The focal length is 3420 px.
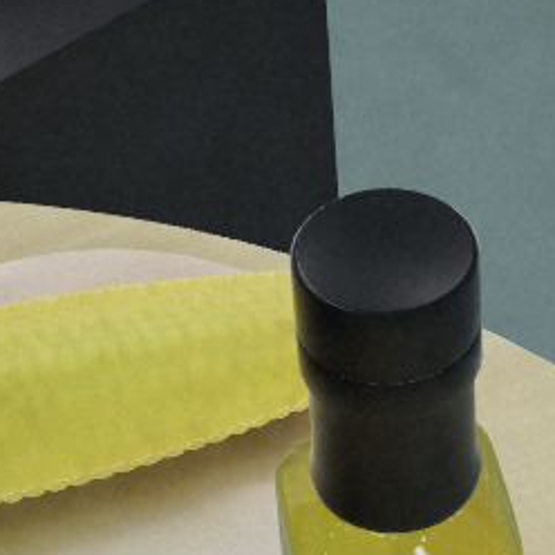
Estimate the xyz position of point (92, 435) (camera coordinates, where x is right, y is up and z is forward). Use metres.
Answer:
(-0.044, -0.037, 0.808)

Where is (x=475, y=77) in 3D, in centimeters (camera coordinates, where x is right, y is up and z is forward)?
(11.7, 11.8, 202.5)

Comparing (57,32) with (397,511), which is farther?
(57,32)

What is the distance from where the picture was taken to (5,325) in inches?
31.91

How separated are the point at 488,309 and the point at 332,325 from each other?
129.6 cm

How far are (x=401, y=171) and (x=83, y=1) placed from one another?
1.005 metres

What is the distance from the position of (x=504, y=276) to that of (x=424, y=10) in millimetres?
234

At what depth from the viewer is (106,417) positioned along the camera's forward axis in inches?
31.82

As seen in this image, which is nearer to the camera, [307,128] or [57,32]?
[57,32]

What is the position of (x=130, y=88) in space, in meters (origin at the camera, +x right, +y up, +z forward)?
(-0.042, 0.055, 0.989)

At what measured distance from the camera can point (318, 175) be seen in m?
1.068

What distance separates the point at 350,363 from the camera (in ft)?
1.971

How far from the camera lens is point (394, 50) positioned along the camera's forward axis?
80.54 inches

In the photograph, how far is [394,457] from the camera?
61.8 cm

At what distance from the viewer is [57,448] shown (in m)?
0.806

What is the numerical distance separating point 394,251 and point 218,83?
41.6 cm

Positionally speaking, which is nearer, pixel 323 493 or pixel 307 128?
pixel 323 493

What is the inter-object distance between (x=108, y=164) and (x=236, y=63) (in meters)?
0.049

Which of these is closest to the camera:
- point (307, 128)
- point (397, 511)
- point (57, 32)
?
point (397, 511)

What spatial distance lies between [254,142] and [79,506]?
9.16 inches

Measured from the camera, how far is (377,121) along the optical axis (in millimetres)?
2002

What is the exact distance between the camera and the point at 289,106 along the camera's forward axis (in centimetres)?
104.0

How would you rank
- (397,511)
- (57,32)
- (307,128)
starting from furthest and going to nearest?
(307,128) > (57,32) > (397,511)
